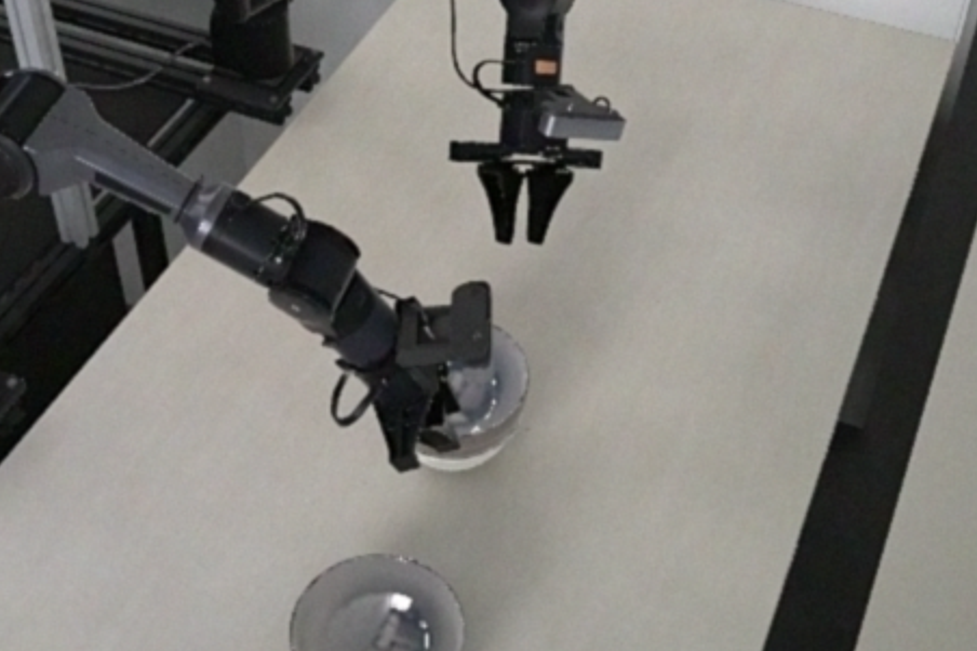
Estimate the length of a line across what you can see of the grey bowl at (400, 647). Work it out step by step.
Physical size ≈ 14.3 cm
Edges: (290, 623), (466, 623)
Apparent size = 466 − 290 = 176 px
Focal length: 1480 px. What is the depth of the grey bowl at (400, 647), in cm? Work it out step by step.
Depth = focal length × physical size / apparent size = 1480 × 14.3 / 176 = 120.2 cm
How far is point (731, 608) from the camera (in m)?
1.26
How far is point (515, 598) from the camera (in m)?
1.28
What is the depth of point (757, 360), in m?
1.48
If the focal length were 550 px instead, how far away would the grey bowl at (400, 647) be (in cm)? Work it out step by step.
Depth = focal length × physical size / apparent size = 550 × 14.3 / 176 = 44.7 cm
